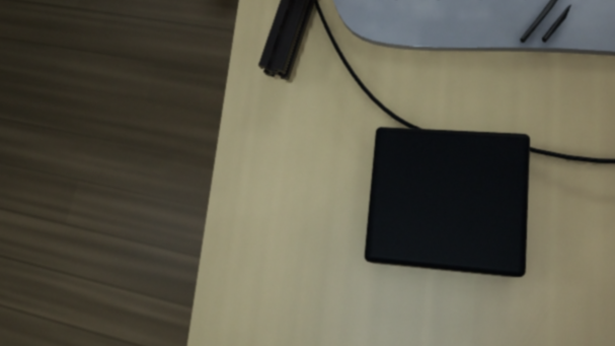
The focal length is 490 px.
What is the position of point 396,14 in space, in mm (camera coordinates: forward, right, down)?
(475, 87, -154)

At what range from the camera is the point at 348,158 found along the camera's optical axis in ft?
1.532

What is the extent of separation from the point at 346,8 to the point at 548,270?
0.310 metres

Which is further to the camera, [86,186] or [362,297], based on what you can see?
[86,186]

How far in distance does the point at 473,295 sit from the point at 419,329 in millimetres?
55

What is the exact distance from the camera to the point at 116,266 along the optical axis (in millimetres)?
1330

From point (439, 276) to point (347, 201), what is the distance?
108mm

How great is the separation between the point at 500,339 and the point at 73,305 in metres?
1.237

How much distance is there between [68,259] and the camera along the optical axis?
1.367m

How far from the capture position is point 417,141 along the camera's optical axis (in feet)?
1.318

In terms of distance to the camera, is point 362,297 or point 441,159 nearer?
point 441,159

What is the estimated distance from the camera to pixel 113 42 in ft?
4.831

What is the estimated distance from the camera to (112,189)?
1.378m

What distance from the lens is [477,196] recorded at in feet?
1.250

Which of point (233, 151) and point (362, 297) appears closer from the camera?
point (362, 297)

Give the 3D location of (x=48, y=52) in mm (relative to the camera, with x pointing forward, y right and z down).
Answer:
(1518, -771, -359)

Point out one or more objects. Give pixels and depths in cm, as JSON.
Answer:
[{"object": "black box", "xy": [425, 180], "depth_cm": 39.4}]

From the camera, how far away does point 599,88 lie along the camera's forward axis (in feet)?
1.394
